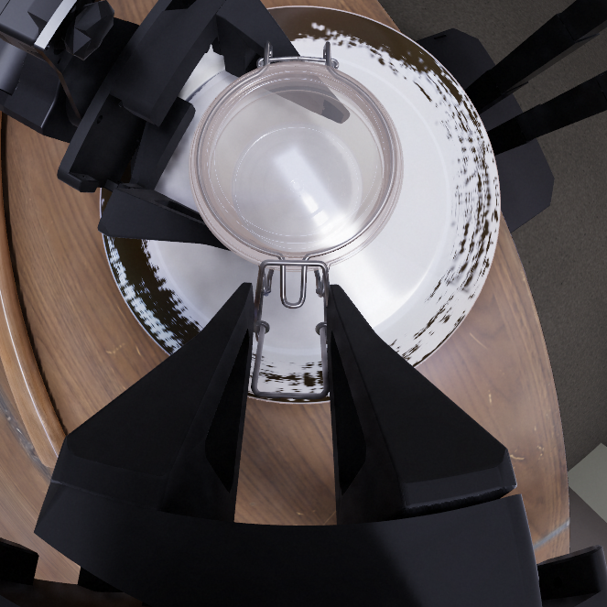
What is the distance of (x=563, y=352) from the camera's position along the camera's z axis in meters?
1.181

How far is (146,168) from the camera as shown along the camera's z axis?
0.157 meters

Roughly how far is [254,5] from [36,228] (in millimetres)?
231

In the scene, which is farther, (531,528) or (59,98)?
(531,528)

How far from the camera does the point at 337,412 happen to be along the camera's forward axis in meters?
0.097

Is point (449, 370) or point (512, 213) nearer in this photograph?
point (449, 370)

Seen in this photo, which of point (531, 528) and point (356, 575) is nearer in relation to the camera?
point (356, 575)

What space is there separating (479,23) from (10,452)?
1722 mm

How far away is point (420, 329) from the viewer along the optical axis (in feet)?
0.716

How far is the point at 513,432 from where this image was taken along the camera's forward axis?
25.1cm

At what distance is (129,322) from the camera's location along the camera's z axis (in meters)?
0.227

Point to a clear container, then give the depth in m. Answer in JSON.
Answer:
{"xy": [260, 187], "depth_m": 0.107}

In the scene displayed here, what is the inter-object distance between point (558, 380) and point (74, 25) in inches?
66.44

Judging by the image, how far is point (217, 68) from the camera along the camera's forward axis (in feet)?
0.611

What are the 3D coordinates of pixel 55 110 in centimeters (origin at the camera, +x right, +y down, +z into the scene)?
(-10.9, -8.0, 10.7)

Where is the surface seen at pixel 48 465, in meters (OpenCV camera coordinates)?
(-0.217, 0.154, 0.227)

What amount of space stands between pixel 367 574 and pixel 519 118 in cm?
64.3

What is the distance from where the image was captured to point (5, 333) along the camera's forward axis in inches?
7.96
